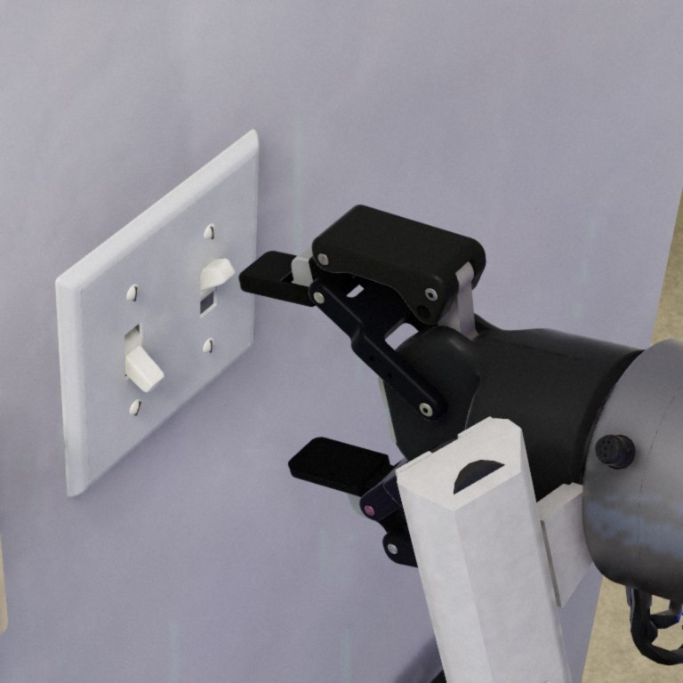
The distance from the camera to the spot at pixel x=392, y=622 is 121 cm.
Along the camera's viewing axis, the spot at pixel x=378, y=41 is 88 cm out.
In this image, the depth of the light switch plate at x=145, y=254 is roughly 78 cm.
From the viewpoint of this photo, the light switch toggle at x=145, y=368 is 81 cm away.
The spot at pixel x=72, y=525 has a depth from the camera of 84 cm.
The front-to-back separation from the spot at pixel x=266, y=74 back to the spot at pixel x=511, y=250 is 30 cm.
